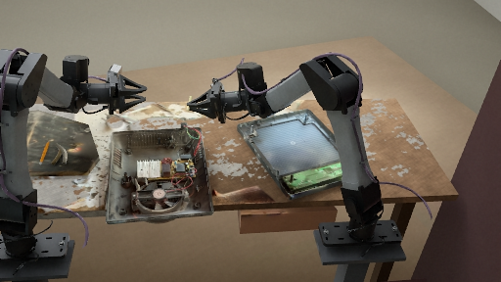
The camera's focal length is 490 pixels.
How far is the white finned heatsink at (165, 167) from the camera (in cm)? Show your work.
True size ≈ 15.8 cm
Edges: (138, 169), (194, 165)
Apparent size = sqrt((194 - 138)^2 + (169 - 165)^2) = 56 px
Depth = focal length * true size / apparent size = 490 * 15.8 / 56 = 138.2 cm
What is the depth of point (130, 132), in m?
1.471
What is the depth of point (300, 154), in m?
1.516
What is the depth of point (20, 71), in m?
0.981
